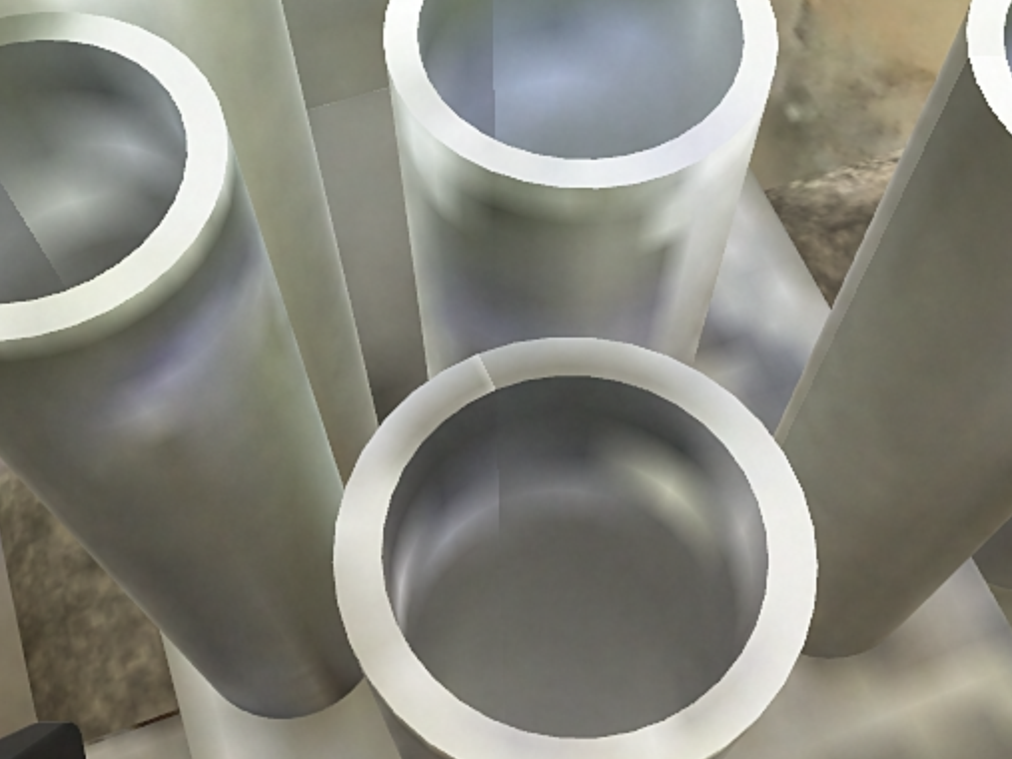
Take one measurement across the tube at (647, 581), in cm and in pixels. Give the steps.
True span ≈ 4.3 cm
Opposite edges: (375, 702), (808, 510)
Apparent span = √((808 − 375)² + (702 − 510)²) = 474 px
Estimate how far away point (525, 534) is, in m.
0.151
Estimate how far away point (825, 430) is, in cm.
19.7
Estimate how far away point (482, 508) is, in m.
0.137
